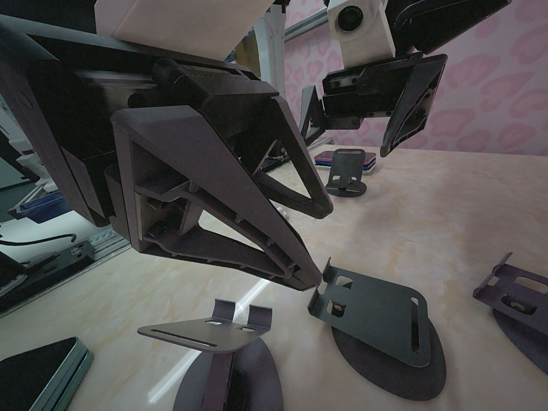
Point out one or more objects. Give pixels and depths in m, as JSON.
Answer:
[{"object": "blue crate", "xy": [57, 204], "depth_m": 0.455}, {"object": "phone stand", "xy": [525, 305], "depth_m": 0.129}]

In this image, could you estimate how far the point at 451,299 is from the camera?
0.15 meters

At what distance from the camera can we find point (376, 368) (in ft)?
0.41

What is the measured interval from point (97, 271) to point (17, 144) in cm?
71.0

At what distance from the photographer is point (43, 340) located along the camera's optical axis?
0.18 meters

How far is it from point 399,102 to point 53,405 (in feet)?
1.28

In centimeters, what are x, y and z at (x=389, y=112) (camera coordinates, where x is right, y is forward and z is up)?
(14.7, 20.4, 11.8)

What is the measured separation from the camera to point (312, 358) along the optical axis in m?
0.14

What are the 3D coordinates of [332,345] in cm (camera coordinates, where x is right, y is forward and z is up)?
(5.2, 14.1, -12.3)

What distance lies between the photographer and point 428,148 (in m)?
0.52

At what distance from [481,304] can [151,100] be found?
28.1 cm

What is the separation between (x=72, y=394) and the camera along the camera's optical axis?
14.1 cm

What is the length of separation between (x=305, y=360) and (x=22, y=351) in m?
0.31

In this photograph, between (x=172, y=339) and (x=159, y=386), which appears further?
(x=159, y=386)

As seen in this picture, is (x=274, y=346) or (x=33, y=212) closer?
(x=274, y=346)

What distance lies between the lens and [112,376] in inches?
5.80

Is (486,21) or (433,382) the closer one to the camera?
(433,382)

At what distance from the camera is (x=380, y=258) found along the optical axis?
0.20 meters
